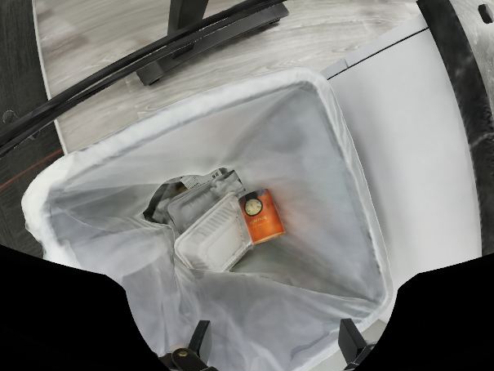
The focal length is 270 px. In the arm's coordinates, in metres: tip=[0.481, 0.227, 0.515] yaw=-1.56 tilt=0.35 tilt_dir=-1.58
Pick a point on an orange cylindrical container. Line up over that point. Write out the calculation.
Orange cylindrical container: at (256, 213)
Going straight down, the gripper lands at: (197, 224)
Error right in the image ≈ 0.113 m
Error up in the image ≈ 0.034 m
Image right, in the arm's axes = (cos(yaw), sin(yaw)) = (cos(-1.56), sin(-1.56)) = (0.011, -1.000)
Image up, in the arm's axes = (-sin(yaw), cos(yaw)) = (1.000, 0.011)
Move = error right × image right + error up × image up = 0.113 × (0.011, -1.000) + 0.034 × (1.000, 0.011) = (0.035, -0.113) m
New position = tip + move = (0.481, 0.227) + (0.035, -0.113) = (0.516, 0.114) m
Length of the move = √(0.035² + (-0.113)²) = 0.118 m
Lined up before the move (within 0.02 m)? 0.118 ≥ 0.02, so no
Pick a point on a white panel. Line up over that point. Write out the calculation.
White panel: at (340, 63)
Going straight down, the gripper lands at: (197, 224)
Error right in the image ≈ 0.186 m
Error up in the image ≈ 0.293 m
Image right, in the arm's axes = (cos(yaw), sin(yaw)) = (cos(-1.56), sin(-1.56)) = (0.011, -1.000)
Image up, in the arm's axes = (-sin(yaw), cos(yaw)) = (1.000, 0.011)
Move = error right × image right + error up × image up = 0.186 × (0.011, -1.000) + 0.293 × (1.000, 0.011) = (0.295, -0.183) m
New position = tip + move = (0.481, 0.227) + (0.295, -0.183) = (0.776, 0.044) m
Length of the move = √(0.295² + (-0.183)²) = 0.347 m
Lined up before the move (within 0.02 m)? 0.347 ≥ 0.02, so no
